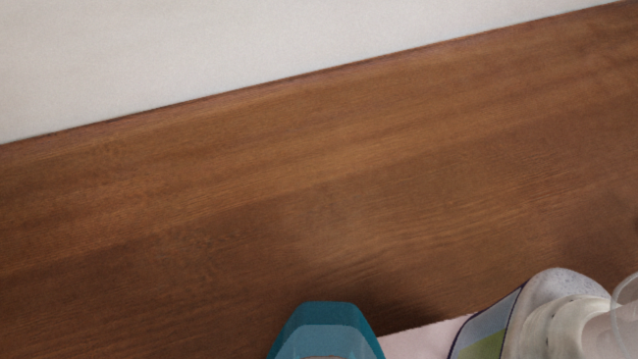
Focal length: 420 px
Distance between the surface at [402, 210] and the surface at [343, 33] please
20.6 centimetres

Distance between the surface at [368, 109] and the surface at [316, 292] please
21.2 centimetres

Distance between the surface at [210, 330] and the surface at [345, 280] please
11.9 centimetres

